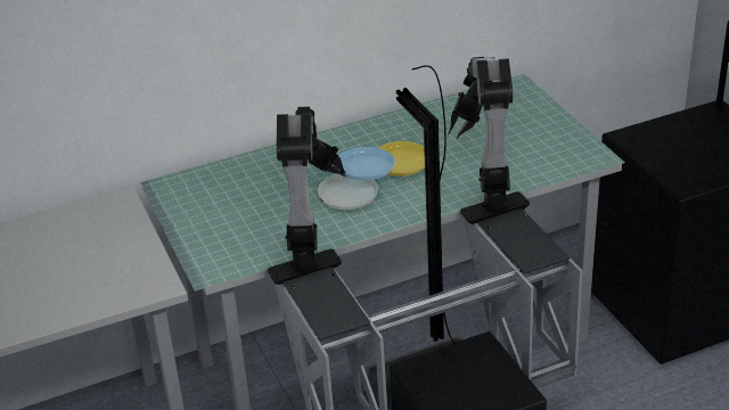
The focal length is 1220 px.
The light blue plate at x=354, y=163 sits 3.70 metres from the camera.
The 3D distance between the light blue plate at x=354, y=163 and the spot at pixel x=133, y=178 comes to 0.69 metres.
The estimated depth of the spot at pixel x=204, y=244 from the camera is 3.53 metres.
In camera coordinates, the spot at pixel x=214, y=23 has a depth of 3.63 metres.
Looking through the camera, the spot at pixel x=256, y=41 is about 3.73 metres away.
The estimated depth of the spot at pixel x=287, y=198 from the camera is 3.70 metres.
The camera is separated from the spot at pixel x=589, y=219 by 3.90 metres.
